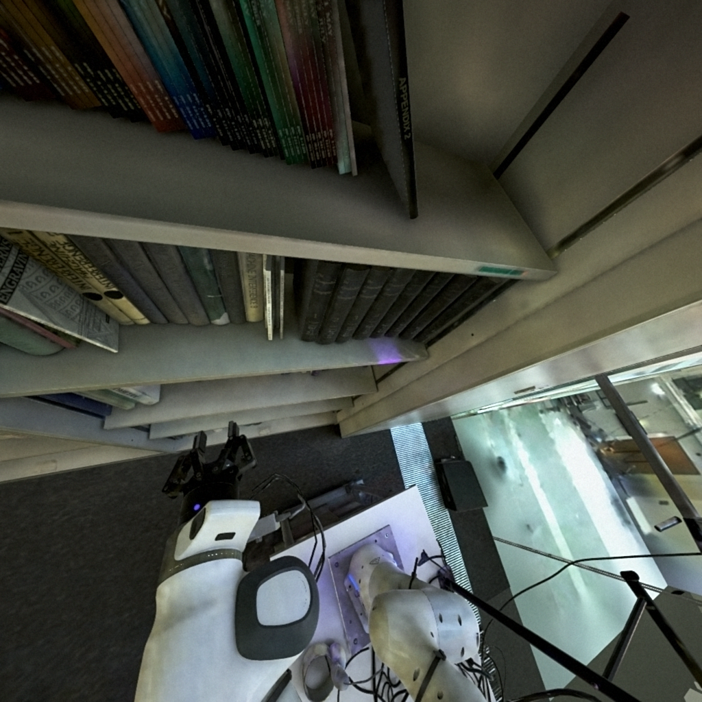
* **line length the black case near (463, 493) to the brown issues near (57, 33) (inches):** 88.2
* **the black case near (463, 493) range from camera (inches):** 66.9
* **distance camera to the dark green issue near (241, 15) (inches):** 7.5
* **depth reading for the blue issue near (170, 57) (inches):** 8.0
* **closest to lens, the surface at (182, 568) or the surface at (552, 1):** surface at (182, 568)
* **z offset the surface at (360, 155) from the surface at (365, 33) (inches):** 5.1
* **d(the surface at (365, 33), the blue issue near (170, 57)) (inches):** 7.2
